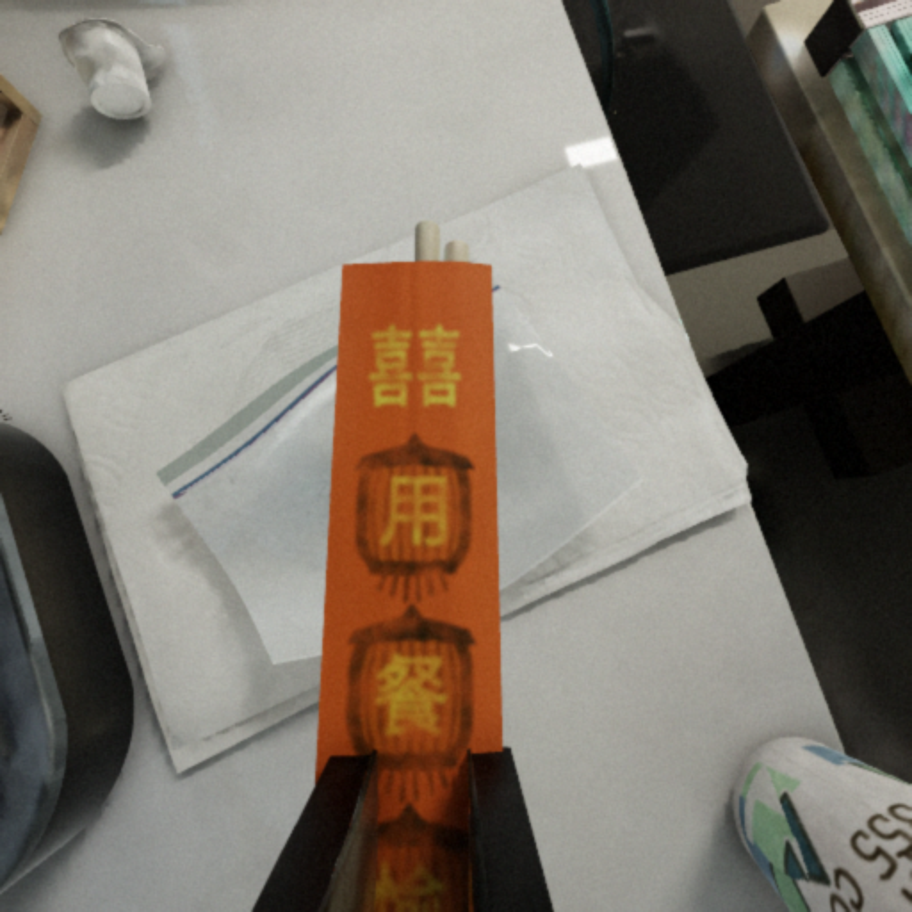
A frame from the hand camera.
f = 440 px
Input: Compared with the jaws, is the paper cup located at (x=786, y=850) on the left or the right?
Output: Right.
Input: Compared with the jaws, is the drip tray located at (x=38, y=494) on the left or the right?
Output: Left.
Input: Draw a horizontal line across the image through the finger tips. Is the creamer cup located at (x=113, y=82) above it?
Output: Yes.
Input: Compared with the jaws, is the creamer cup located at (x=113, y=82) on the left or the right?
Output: Left.
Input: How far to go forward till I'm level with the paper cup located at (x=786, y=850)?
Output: About 0.099 m.
